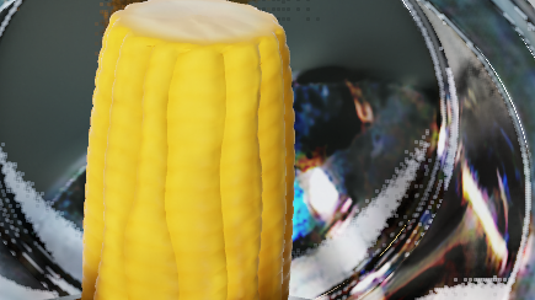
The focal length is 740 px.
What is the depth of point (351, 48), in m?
0.298
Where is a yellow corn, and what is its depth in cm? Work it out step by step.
Location: (209, 263)
Opposite edges: (84, 214), (292, 222)
Size in pixels = sqrt((292 - 84)^2 + (222 - 214)^2) = 208 px
Actual size ≈ 4.7 cm
Distance from the camera = focal length * actual size / size in pixels = 740 * 4.7 / 208 = 16.7 cm
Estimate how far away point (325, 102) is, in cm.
31.3
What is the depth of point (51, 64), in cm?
30.1
